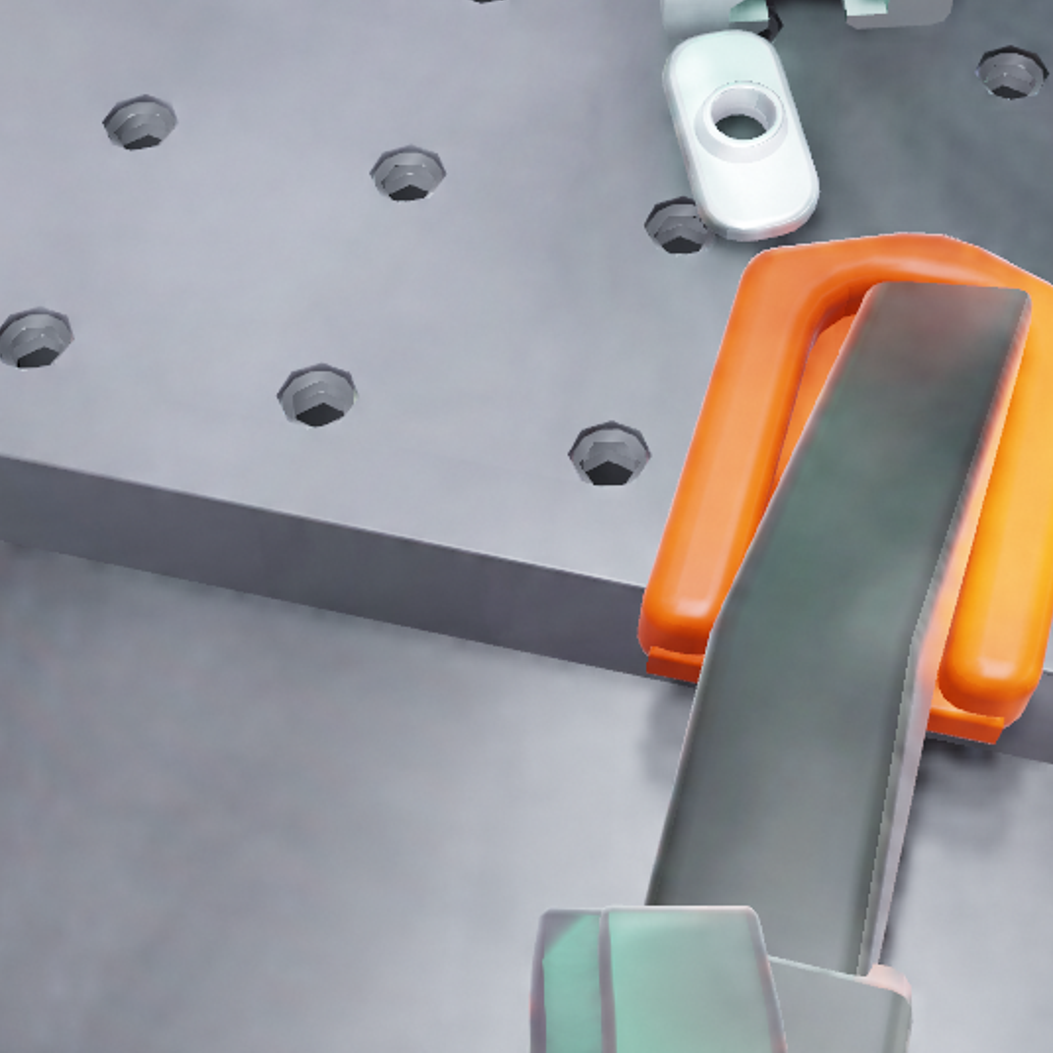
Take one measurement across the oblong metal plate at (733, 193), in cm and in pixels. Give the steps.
True span ≈ 1.1 cm
Edge pixels: (681, 151), (799, 118)
Span in pixels = sqrt((799 - 681)^2 + (151 - 118)^2) = 123 px
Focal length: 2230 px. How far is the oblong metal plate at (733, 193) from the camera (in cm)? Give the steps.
Distance = focal length * true span / span in pixels = 2230 * 1.1 / 123 = 19.9 cm
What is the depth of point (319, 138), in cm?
20.3
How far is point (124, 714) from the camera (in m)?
0.19
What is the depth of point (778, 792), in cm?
13.4
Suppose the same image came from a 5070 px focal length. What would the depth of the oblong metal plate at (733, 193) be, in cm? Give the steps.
Distance = focal length * true span / span in pixels = 5070 * 1.1 / 123 = 45.3 cm
